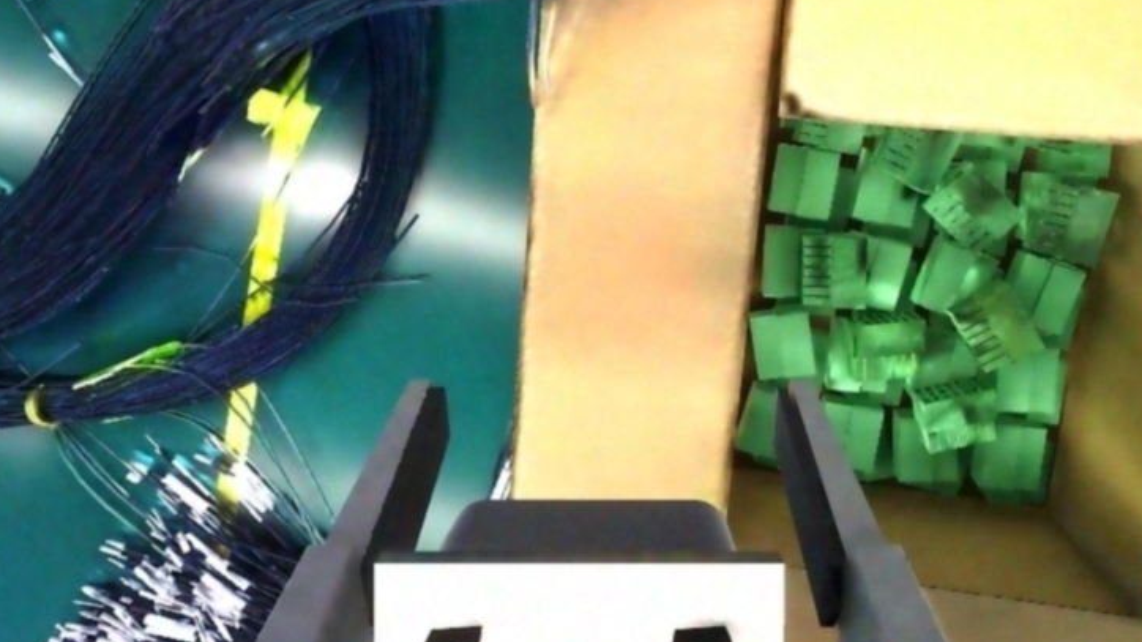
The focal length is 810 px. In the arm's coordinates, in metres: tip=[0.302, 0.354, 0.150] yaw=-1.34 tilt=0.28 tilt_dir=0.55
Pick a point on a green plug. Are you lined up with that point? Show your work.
Green plug: pixel (966, 415)
Spot straight below the gripper: (642, 304)
Error right in the image: about 0.111 m
Error up in the image: about -0.048 m
Image right, in the arm's axes = (cos(yaw), sin(yaw)) = (cos(-1.34), sin(-1.34)) = (0.229, -0.973)
Image up, in the arm's axes = (-sin(yaw), cos(yaw)) = (0.973, 0.229)
Move = error right * image right + error up * image up = 0.111 * (0.229, -0.973) + (-0.048) * (0.973, 0.229) = (-0.021, -0.119) m
Goal = tip + move = (0.302, 0.354) + (-0.021, -0.119) = (0.281, 0.235) m
Distance to move = sqrt((-0.021)^2 + (-0.119)^2) = 0.121 m
Lined up (within 0.02 m)? 0.121 >= 0.02, so no
